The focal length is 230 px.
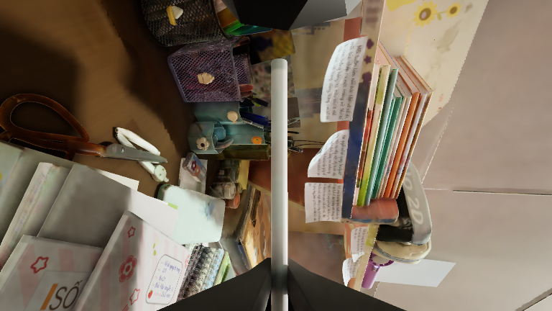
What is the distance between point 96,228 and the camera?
180 mm

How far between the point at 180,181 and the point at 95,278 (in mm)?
194

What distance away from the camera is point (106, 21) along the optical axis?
233 millimetres

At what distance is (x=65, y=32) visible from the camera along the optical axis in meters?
0.196

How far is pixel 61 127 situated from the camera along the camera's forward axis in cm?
19.4

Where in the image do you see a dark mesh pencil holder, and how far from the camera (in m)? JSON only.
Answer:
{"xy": [172, 16], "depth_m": 0.267}

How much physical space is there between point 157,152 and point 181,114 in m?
0.086

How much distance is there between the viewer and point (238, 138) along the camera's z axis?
42.7 centimetres

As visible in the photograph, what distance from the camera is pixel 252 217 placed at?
1.618 feet

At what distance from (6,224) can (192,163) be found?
230 mm

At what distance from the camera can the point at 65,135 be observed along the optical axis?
0.193 m

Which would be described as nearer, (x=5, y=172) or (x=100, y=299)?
(x=5, y=172)

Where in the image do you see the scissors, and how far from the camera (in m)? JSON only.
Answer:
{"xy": [31, 136], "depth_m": 0.169}

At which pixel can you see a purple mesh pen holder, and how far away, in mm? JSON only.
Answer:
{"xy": [172, 60], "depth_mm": 325}

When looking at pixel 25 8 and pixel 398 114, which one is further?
pixel 398 114

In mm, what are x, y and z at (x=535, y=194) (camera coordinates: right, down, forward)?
(661, 98, 581)

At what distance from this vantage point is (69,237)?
0.158m

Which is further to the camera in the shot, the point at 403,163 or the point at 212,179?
the point at 212,179

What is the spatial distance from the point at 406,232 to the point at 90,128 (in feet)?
1.571

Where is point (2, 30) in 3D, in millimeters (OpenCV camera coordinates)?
(-188, -86, 158)
